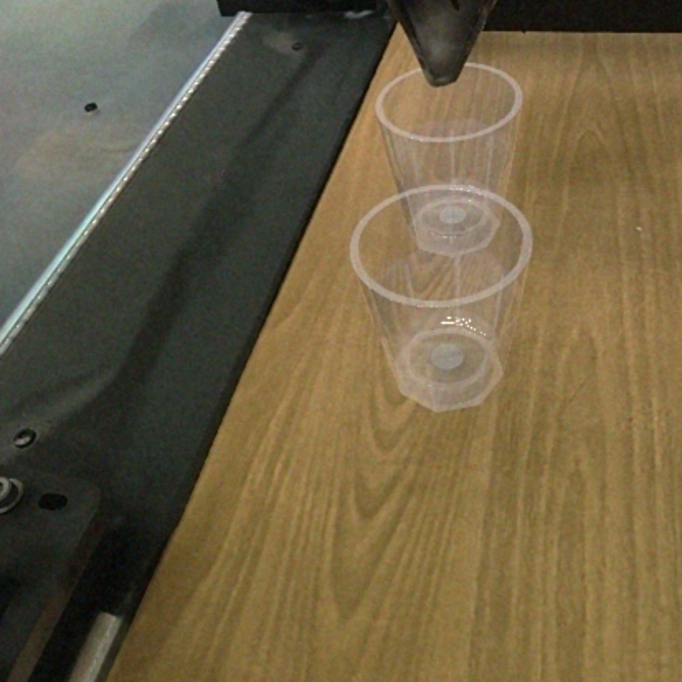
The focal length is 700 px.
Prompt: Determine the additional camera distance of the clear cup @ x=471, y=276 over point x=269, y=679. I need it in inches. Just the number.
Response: 2.2

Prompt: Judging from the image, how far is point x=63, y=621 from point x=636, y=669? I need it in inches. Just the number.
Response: 7.4

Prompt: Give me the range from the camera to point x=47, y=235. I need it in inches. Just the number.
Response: 16.1

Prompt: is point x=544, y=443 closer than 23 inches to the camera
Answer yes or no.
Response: yes

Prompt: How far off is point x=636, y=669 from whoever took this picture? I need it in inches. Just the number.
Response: 8.4

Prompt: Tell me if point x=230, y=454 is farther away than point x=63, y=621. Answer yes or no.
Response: yes

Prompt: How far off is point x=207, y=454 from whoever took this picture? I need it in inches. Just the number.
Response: 11.4

